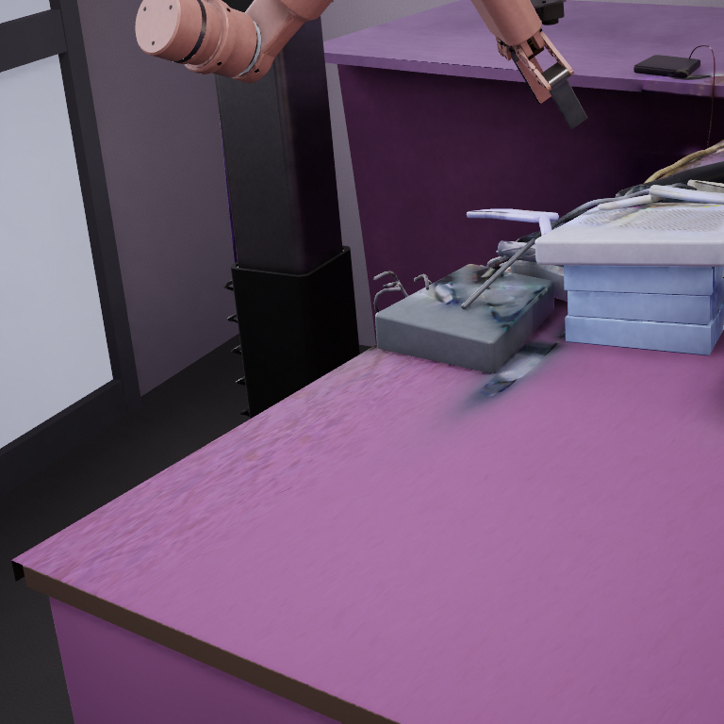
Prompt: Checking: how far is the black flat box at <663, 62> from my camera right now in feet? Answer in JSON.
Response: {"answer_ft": 6.9}

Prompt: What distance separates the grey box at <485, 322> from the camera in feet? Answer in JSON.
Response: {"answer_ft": 4.0}

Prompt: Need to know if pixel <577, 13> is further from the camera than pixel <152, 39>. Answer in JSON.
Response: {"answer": true}

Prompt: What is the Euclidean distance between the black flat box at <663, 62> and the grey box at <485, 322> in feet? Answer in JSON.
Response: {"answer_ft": 3.3}

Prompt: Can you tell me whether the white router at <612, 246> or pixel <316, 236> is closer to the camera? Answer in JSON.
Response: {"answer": "white router at <612, 246>"}

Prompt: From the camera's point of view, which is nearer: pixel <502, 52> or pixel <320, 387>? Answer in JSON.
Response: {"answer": "pixel <320, 387>"}

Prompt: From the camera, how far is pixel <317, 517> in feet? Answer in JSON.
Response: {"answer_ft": 3.3}

